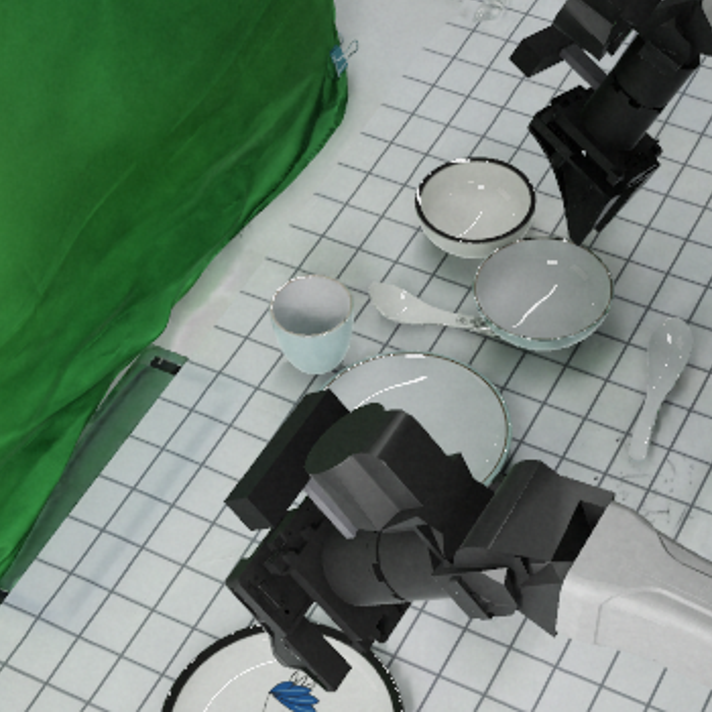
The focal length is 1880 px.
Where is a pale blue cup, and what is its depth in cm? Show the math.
Location: (300, 314)
Edges: (311, 275), (311, 373)
Size in pixels = 373 - 275 = 98 px
Physical size ≈ 8.7 cm
Distance from the camera = focal length * physical size / size in pixels = 1880 * 8.7 / 98 = 166.9 cm
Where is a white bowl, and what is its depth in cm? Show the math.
Location: (464, 224)
Edges: (414, 207), (535, 207)
Size in pixels = 535 - 414 = 121 px
Physical size ≈ 11.1 cm
Distance from the camera = focal length * physical size / size in pixels = 1880 * 11.1 / 121 = 172.5 cm
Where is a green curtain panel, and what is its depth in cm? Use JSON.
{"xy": [269, 92], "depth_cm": 176.5}
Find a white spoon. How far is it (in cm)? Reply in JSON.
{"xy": [664, 371], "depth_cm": 166.4}
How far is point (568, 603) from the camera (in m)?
0.993
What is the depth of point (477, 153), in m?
1.864
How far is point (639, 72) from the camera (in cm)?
157.6
